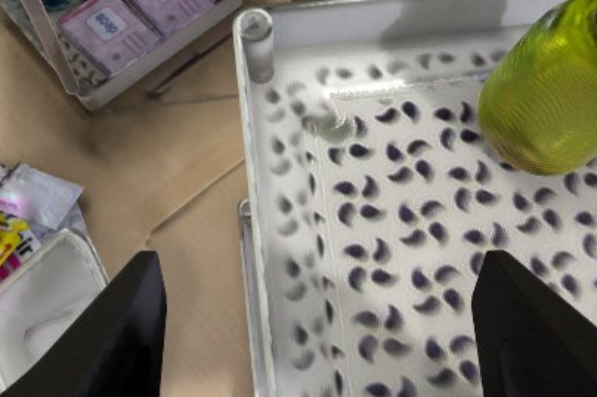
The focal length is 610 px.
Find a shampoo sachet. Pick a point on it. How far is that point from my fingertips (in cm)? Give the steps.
Where the fingertips would meet: at (320, 274), depth ≈ 10.5 cm
Shampoo sachet: at (45, 198), depth ≈ 45.5 cm
Ahead = object depth − fingertip depth = 45.5 − 10.5 = 35.0 cm
Right of the fingertips ≈ -18.3 cm
Down from the fingertips ≈ -2.1 cm
Straight-line distance = √(ahead² + right² + down²) = √(35.0² + (-18.3)² + (-2.1)²) = 39.6 cm
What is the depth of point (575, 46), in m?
0.187
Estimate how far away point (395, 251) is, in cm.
23.3
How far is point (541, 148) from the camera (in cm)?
21.8
